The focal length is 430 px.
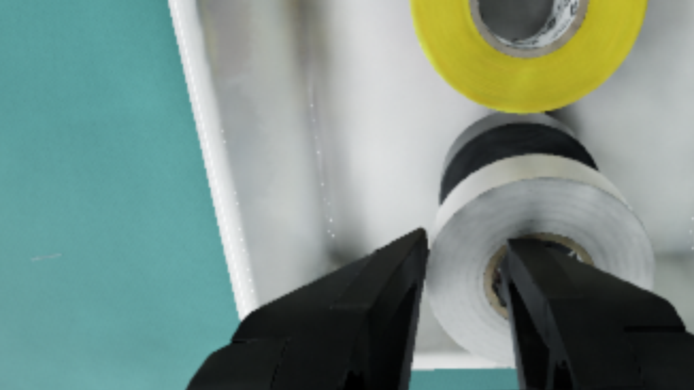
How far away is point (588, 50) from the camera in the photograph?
11.6 cm

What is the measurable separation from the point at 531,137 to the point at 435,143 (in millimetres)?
45

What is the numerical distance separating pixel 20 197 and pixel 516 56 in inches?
8.63

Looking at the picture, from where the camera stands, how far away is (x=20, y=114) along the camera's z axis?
0.213 metres

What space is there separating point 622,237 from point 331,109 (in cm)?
12.5

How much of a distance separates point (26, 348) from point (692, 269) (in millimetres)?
324

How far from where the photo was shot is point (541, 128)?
149 millimetres

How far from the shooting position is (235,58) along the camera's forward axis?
15.7cm

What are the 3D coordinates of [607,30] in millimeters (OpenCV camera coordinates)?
(82, -51, 112)

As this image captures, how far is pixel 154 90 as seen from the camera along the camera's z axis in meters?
0.193

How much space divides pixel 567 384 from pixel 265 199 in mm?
128

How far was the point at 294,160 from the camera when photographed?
19.0 cm

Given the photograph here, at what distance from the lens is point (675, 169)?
0.159 meters

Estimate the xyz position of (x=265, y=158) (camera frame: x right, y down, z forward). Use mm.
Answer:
(-26, -16, 177)

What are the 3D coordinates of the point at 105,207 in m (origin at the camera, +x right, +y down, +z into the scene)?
(-0.096, 0.001, 0.226)

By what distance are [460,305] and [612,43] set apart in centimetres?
10.1

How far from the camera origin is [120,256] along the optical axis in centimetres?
23.7

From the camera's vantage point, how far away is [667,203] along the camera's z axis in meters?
0.167
